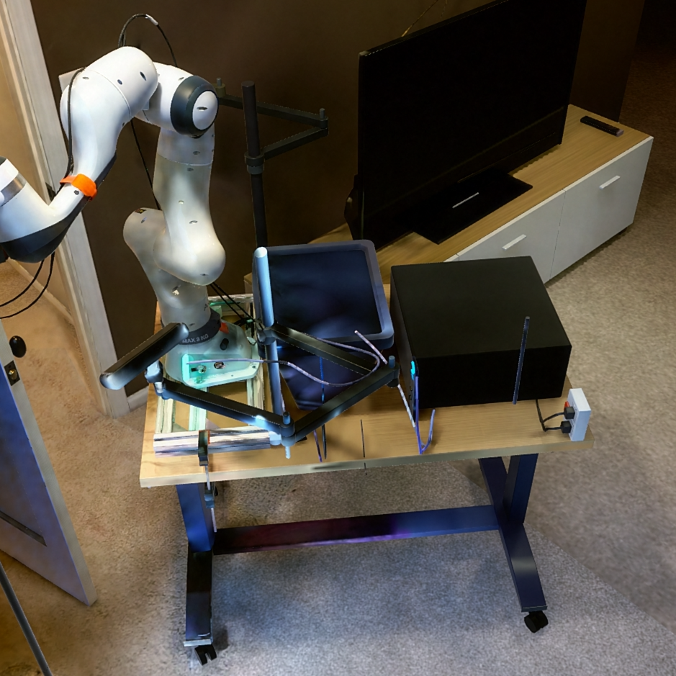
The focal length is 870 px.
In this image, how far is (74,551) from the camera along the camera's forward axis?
2277 millimetres

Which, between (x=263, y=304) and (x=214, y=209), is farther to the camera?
(x=214, y=209)

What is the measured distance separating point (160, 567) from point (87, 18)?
1.521 meters

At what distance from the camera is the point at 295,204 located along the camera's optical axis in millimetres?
3077

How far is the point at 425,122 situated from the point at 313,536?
1.324 metres

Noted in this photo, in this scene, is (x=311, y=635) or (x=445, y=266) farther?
(x=311, y=635)

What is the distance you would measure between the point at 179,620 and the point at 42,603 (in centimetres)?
39.8

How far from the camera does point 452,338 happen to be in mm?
1902

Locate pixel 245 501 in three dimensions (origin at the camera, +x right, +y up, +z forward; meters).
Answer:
(-0.288, -0.510, 2.707)

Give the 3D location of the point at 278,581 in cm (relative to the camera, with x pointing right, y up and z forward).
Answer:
(-17.1, -69.8, 248.7)

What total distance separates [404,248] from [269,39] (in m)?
0.801

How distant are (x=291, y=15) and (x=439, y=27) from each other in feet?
1.489

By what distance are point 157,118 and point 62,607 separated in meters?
1.505

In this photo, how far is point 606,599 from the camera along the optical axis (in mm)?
2432

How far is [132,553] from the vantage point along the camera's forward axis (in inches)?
100.98

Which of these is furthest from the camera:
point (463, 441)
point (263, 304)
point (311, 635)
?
point (311, 635)

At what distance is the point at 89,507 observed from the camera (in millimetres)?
2695

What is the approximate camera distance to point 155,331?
7.161 feet

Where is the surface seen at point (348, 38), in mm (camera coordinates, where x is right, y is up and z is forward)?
(36, 988, 2858)

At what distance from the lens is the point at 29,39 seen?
2121mm

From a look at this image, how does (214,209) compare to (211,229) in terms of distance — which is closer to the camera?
(211,229)

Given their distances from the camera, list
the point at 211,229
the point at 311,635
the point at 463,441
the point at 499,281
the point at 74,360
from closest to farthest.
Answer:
1. the point at 211,229
2. the point at 463,441
3. the point at 499,281
4. the point at 311,635
5. the point at 74,360

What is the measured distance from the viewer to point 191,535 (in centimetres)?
237.4
